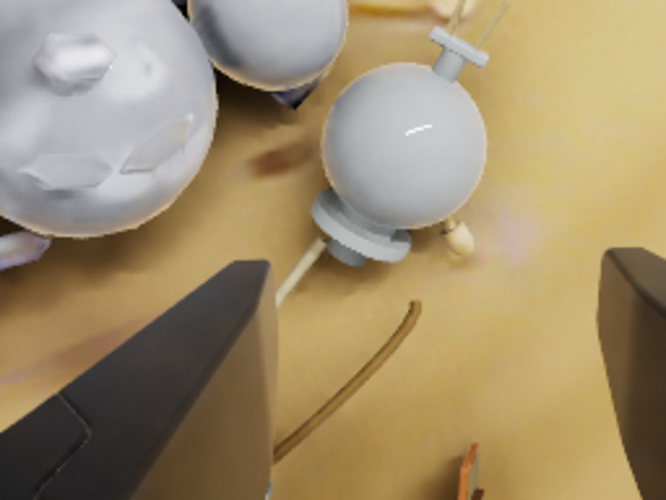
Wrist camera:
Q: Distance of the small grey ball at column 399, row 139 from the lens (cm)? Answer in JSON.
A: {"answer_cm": 13.8}
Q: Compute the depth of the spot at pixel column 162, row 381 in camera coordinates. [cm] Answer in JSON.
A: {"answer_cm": 7.8}
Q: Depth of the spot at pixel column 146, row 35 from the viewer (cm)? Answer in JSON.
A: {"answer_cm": 13.1}
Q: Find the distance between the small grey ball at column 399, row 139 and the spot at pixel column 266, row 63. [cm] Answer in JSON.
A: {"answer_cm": 2.1}
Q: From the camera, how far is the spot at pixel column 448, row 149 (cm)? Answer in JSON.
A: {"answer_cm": 13.9}
